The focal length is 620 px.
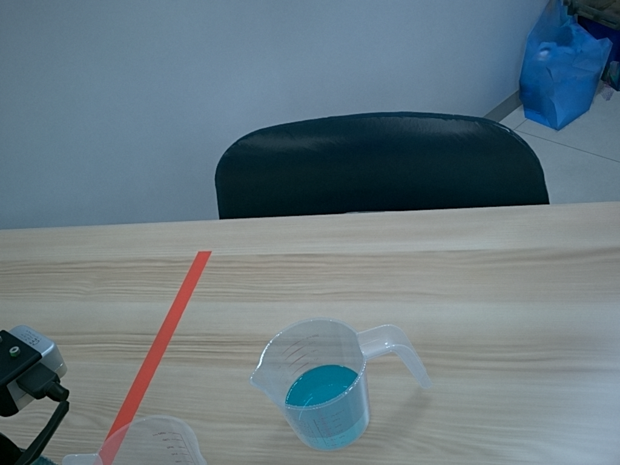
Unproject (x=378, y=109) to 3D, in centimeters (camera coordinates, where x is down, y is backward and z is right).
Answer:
(-35.8, -178.6, 19.9)

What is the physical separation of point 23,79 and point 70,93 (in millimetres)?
90

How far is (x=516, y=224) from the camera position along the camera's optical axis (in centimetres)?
71.0

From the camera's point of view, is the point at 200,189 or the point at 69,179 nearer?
the point at 69,179

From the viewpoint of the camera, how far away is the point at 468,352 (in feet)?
1.95

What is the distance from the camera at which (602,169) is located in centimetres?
188.1

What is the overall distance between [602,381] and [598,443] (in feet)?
0.20

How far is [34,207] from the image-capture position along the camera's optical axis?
1.25 meters

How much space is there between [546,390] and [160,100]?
1045 millimetres

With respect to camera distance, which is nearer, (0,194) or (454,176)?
(454,176)

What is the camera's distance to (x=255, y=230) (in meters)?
0.81

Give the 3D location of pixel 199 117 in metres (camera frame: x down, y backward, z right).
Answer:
(-0.265, -1.413, -0.254)

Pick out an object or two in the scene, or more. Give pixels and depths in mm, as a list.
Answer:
- clear measuring cup [334, 384]: 567 mm

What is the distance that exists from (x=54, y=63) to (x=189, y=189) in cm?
42.3

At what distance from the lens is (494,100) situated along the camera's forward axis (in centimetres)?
214.5

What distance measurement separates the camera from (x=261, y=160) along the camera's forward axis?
2.853ft

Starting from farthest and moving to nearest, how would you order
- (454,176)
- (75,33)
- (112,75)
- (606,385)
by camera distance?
(112,75) > (75,33) > (454,176) > (606,385)

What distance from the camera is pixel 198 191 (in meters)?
1.49
